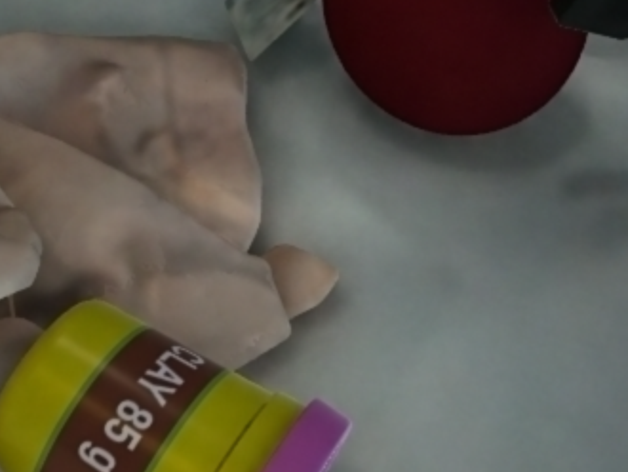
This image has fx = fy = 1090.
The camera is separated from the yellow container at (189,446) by 184 millimeters.
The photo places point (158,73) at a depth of 296 millimeters.
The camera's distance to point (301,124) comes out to 314 millimeters.
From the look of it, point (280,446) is 183 millimeters from the camera.
